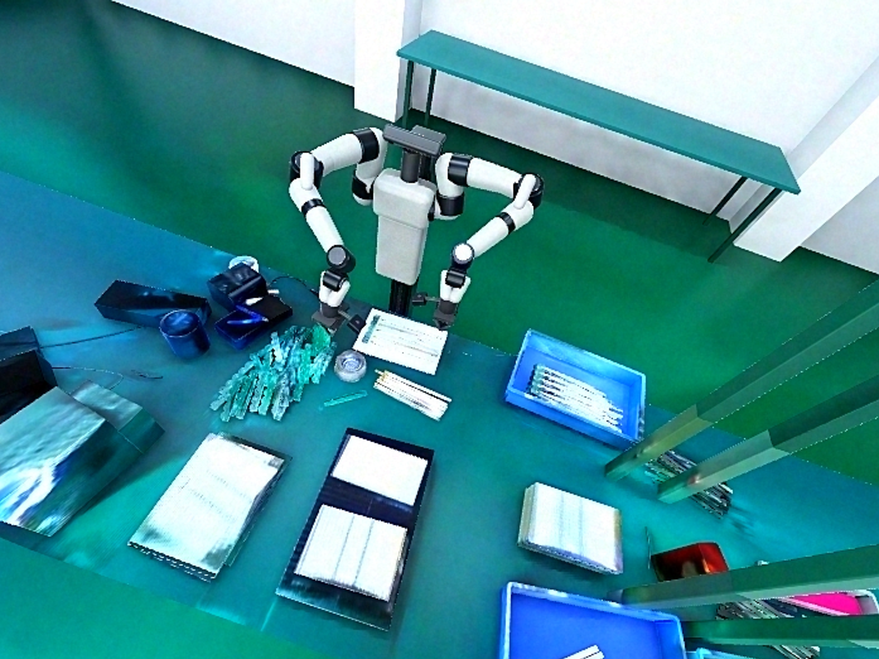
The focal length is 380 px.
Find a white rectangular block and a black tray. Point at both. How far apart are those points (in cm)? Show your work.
White rectangular block: pixel (553, 508), depth ≈ 100.3 cm
Black tray: pixel (390, 509), depth ≈ 97.8 cm
Gap in the image plane ≈ 42.3 cm
Depth gap = 100.3 − 97.8 = 2.5 cm
Total distance = √(gap in the image plane² + depth gap²) = √(42.3² + 2.5²) = 42.4 cm
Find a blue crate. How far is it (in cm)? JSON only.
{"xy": [575, 364], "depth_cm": 141.8}
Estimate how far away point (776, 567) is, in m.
0.60
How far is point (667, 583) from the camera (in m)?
0.80
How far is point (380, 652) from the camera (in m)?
0.84
